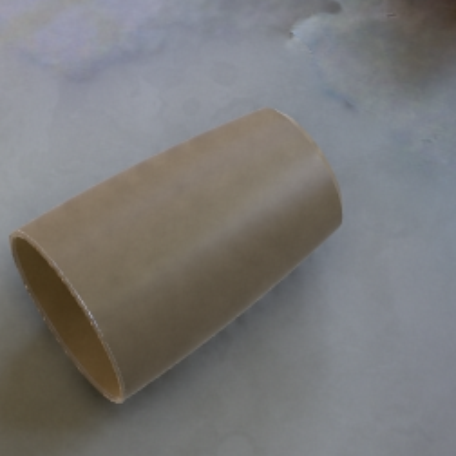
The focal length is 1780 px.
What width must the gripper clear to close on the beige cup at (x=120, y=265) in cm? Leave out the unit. 6.3
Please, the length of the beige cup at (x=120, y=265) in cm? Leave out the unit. 12.0
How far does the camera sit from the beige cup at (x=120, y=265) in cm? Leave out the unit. 58.9
